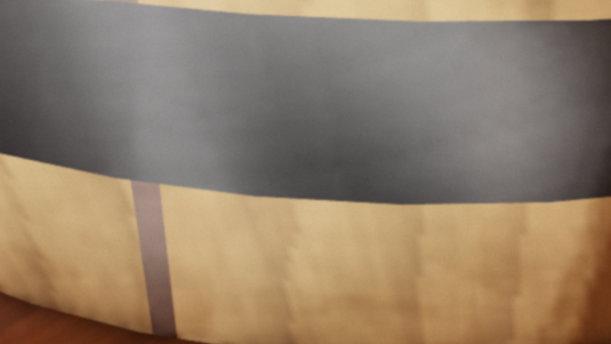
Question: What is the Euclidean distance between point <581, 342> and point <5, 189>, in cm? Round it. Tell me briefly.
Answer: The actual distance between point <581, 342> and point <5, 189> is close to 3 centimeters.

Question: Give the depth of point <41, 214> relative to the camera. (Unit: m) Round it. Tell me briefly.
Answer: From the viewpoint of this photo, point <41, 214> is 0.03 meters away.

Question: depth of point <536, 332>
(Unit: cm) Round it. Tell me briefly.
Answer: In this image, the depth of point <536, 332> is roughly 3 centimeters.

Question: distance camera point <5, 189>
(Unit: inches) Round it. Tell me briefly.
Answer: Along the camera's viewing axis, point <5, 189> is 1 inch out.

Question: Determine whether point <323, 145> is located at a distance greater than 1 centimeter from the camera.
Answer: Yes

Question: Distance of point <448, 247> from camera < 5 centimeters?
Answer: Yes

